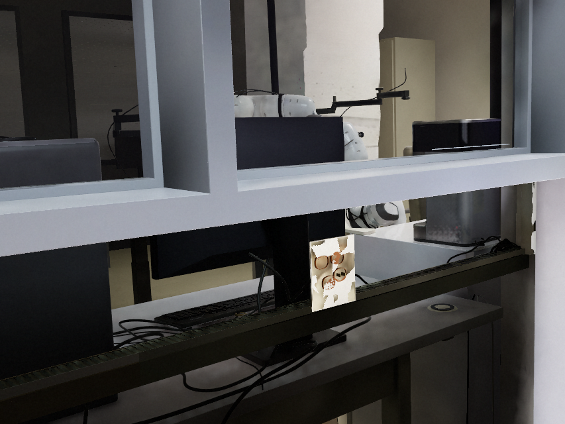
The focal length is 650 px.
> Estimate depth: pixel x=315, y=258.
1.25 meters
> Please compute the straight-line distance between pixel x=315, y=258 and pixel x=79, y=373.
0.48 meters
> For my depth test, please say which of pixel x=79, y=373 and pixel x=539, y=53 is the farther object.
pixel x=539, y=53
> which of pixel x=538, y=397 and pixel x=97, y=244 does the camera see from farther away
pixel x=538, y=397
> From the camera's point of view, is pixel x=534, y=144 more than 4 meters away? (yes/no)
no
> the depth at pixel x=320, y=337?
1.48 meters
